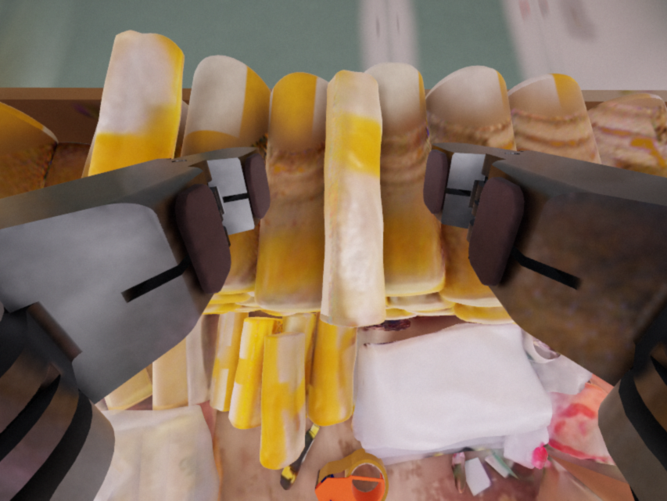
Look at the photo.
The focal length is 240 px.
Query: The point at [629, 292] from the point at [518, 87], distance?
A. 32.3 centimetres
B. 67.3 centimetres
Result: A.
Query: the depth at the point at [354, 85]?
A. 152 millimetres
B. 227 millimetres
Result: B.
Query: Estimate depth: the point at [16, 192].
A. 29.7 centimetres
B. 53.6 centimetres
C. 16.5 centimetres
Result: A.
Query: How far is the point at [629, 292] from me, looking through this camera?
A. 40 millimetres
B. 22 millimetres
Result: A.
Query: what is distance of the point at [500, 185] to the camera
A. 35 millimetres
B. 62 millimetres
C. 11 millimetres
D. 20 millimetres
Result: B.
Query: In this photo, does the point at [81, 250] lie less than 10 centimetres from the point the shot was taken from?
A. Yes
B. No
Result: A.
